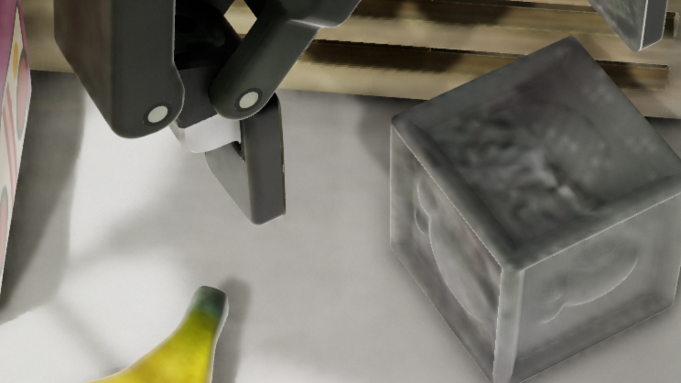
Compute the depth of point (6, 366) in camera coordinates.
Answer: approx. 559 millimetres
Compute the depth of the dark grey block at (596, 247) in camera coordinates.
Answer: approx. 529 millimetres
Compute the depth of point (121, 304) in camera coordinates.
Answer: approx. 570 millimetres
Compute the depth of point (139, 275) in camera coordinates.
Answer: approx. 576 millimetres
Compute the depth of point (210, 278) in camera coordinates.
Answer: approx. 575 millimetres
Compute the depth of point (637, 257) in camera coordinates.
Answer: approx. 543 millimetres
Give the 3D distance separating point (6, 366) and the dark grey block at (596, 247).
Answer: approx. 152 millimetres
